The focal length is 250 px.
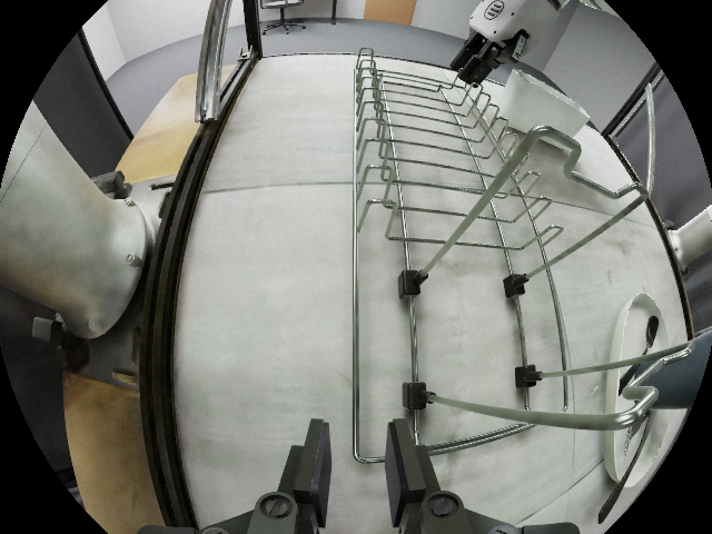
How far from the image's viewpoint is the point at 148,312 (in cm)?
12.3

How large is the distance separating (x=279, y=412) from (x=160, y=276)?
11.7 cm

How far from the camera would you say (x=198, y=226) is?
0.168m

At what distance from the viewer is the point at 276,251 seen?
16.6cm

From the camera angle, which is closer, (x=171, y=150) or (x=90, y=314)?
(x=90, y=314)

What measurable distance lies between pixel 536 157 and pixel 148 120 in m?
0.546

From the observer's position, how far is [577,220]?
8.77 inches

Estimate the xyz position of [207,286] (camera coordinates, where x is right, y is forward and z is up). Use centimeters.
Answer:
(-10.1, 15.1, -1.3)

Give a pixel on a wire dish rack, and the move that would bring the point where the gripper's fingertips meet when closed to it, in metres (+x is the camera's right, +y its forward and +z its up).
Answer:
(406, 278), offset (0.029, 0.058, 0.070)

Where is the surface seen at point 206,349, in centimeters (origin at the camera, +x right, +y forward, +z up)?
(-9.5, 13.5, -5.3)

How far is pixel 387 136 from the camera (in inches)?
8.93

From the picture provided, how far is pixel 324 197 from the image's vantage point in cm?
18.8

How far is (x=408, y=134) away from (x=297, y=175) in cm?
12.7

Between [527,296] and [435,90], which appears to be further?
[435,90]

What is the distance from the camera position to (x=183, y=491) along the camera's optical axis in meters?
0.090

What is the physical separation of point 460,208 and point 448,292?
78 mm

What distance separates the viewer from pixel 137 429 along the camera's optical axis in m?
0.103

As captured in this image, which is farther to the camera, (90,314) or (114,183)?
(114,183)
